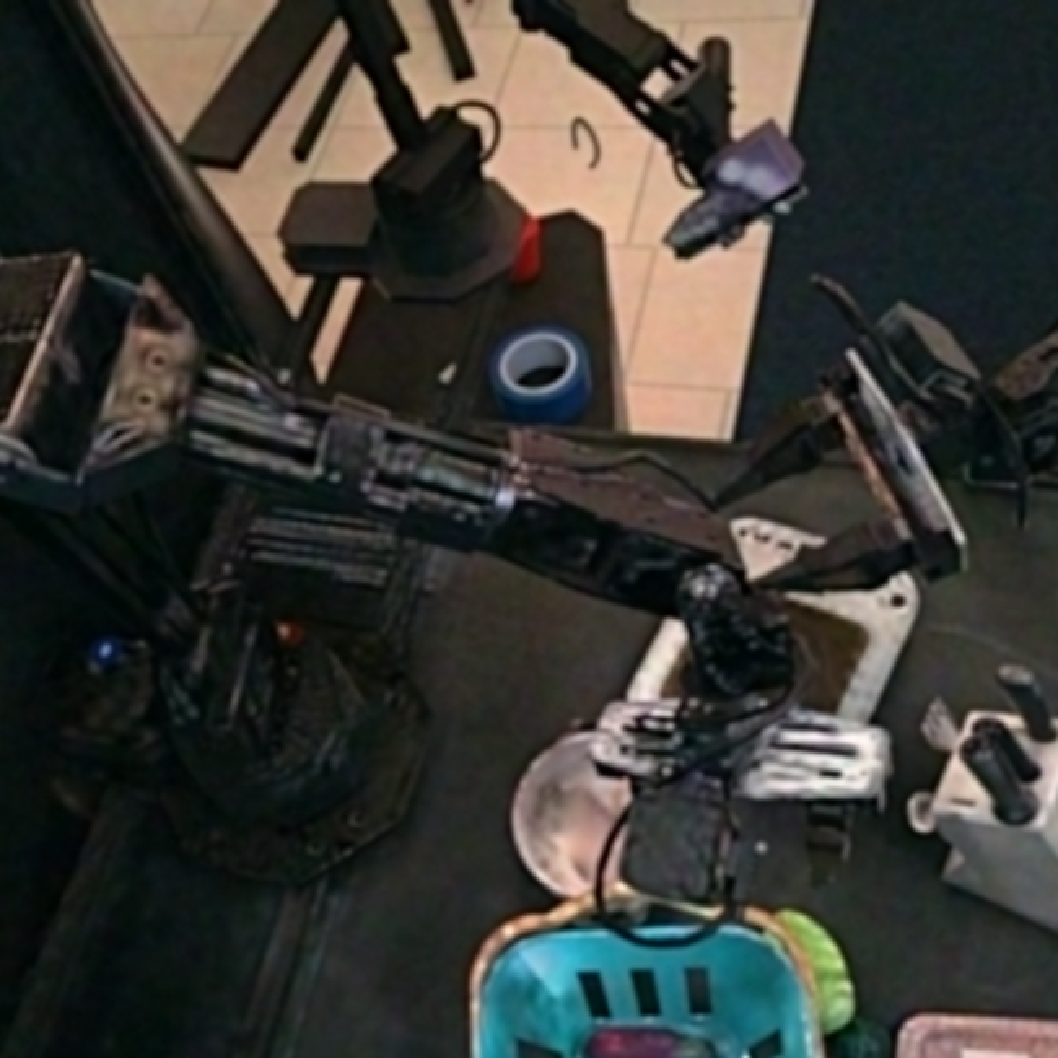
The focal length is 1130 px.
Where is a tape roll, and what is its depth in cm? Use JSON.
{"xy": [518, 410], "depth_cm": 119.0}
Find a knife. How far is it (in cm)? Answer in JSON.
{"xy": [1023, 681], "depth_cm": 58.3}
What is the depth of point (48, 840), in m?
0.850
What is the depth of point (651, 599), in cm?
50.7
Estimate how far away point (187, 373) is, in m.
0.465
